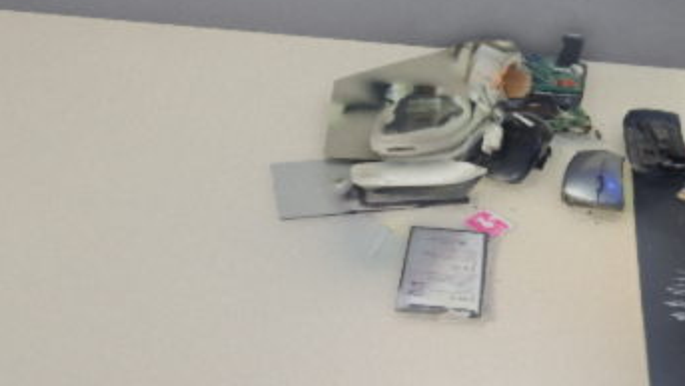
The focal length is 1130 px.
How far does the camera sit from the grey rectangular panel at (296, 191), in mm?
I'd estimate 954 mm.
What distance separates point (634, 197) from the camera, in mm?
Estimated at 948 mm.
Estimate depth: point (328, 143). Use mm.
Somewhere near 996 mm.
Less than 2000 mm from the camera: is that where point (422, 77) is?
Yes.
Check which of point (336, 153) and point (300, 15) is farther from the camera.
It would be point (300, 15).
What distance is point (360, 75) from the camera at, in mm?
Close to 1072 mm.
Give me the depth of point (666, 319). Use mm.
That's 825 mm.
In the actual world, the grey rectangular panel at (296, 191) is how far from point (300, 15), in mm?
It's about 283 mm.
